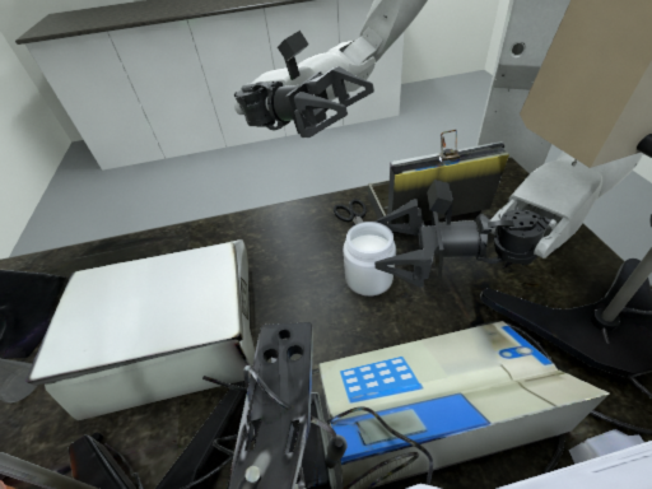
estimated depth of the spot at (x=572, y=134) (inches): 17
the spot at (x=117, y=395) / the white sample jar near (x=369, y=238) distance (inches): 17
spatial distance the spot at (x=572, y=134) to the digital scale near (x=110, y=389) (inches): 26
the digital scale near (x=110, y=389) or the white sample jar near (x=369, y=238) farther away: white sample jar
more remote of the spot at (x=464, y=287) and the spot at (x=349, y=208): spot at (x=349, y=208)
